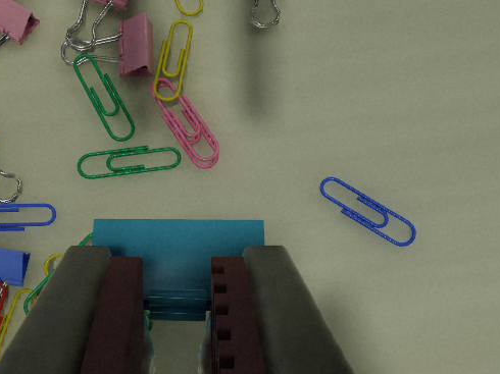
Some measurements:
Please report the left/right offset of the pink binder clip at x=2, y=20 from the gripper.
left: 6.1 cm
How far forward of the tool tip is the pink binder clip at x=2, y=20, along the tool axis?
19.8 cm
